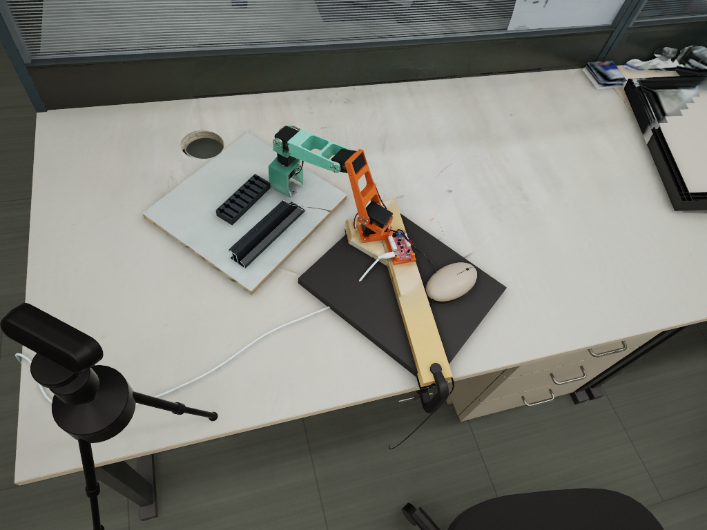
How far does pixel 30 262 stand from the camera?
875 millimetres

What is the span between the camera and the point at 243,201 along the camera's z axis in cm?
97.3

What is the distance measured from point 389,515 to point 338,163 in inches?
41.50

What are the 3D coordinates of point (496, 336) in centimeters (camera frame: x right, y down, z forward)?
(25.7, 12.8, 91.1)

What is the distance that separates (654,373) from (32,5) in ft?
6.613

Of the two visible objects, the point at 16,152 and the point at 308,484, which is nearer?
the point at 308,484

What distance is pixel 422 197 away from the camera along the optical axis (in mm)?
1069

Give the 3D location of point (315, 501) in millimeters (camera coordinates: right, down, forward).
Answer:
(-107, 658, 1414)

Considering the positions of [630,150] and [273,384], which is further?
[630,150]

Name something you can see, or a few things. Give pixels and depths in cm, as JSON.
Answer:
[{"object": "black holder", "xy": [256, 186], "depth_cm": 98.7}, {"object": "mouse", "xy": [442, 290], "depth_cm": 90.3}, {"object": "booklets", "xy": [612, 76], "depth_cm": 135.0}, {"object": "black metal profile rail", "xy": [285, 212], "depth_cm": 95.9}]

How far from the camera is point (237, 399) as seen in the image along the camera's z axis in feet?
2.603

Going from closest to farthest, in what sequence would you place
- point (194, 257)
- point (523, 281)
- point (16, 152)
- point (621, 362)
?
point (194, 257), point (523, 281), point (621, 362), point (16, 152)

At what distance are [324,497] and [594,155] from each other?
3.752 feet

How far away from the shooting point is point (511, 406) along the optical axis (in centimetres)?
155.7

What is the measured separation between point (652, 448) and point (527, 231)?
1047mm

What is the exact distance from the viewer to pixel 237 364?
2.701ft

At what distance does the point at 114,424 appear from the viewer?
0.564m

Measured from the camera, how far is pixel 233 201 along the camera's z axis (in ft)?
3.176
